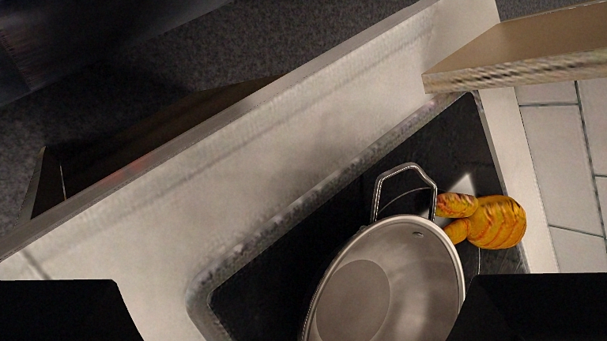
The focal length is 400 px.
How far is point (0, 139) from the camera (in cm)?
63.7
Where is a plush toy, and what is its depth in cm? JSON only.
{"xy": [508, 217], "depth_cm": 22.8}
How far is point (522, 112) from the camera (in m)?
0.26
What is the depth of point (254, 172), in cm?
16.9
